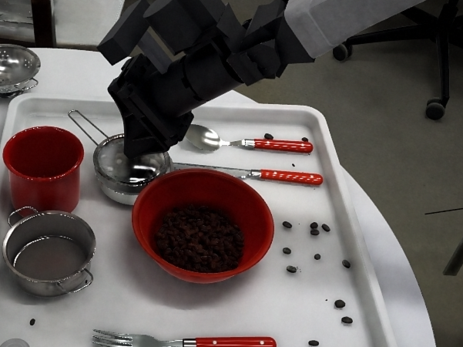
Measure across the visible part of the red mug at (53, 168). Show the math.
True size ≈ 8.3 cm
Opposite edges: (6, 167), (80, 169)
Size in the image = sqrt((80 - 6)^2 + (169 - 167)^2) = 74 px
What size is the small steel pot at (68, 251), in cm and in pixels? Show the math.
True size ≈ 9.5 cm
Opposite edges: (2, 249), (92, 257)
Size in the image = sqrt((92 - 2)^2 + (257 - 249)^2) = 90 px
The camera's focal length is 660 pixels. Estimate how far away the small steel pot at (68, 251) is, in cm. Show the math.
Distance from the camera = focal length * true size / size in the image = 660 * 9.5 / 90 = 69.7 cm
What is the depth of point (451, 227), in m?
1.889
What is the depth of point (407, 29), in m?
2.407
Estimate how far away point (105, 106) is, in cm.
93.1
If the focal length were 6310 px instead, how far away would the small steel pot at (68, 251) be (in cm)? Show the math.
Distance from the camera = focal length * true size / size in the image = 6310 * 9.5 / 90 = 666.1 cm
